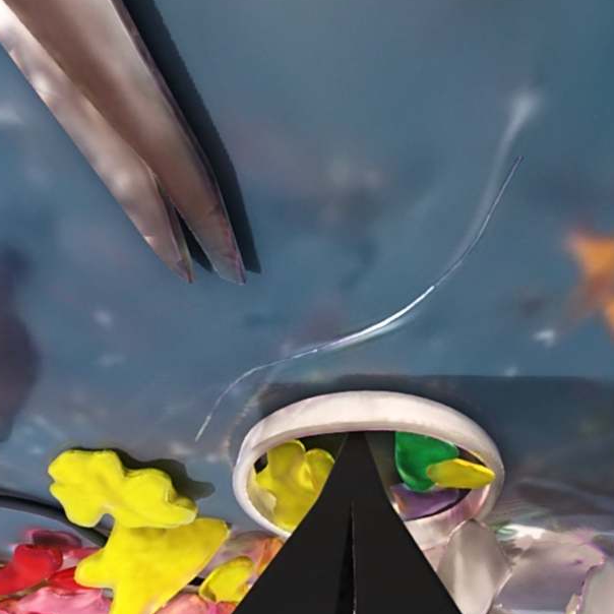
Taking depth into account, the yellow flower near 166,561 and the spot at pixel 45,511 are 0.052 m apart.
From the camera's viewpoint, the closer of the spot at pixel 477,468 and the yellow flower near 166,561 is the spot at pixel 477,468.
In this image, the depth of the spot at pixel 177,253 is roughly 0.077 m.
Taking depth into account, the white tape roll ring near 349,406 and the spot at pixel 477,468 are 0.044 m apart.
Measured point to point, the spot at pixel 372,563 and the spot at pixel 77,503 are 0.138 m apart.
